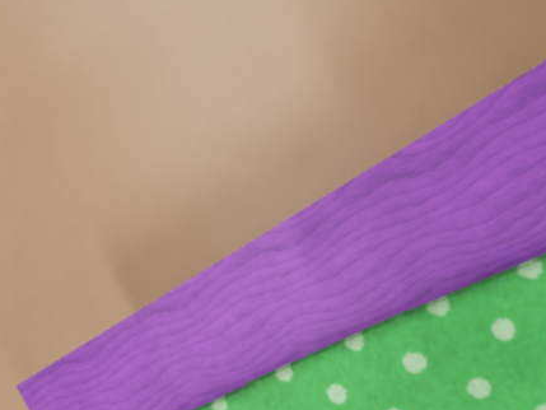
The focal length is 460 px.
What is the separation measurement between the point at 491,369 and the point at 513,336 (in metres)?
0.02

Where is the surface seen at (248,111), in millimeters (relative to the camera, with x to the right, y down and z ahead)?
(-13, -57, 300)

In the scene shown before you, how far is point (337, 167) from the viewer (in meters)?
0.28

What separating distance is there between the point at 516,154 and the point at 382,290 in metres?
0.07

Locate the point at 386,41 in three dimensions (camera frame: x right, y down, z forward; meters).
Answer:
(0.067, -0.091, 0.267)

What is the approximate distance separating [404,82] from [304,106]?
0.197 ft

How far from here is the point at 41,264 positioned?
1.202 feet

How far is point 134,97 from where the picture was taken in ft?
1.08

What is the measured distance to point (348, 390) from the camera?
186mm

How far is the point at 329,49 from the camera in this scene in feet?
0.92

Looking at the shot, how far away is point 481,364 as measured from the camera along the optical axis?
0.544ft

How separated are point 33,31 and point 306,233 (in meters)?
0.28

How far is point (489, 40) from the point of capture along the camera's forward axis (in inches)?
9.73

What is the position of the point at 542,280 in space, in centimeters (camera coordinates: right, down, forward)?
(10.0, 2.8, 15.8)

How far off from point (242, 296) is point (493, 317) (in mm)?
106

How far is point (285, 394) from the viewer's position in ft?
0.64

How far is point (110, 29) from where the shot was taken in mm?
335
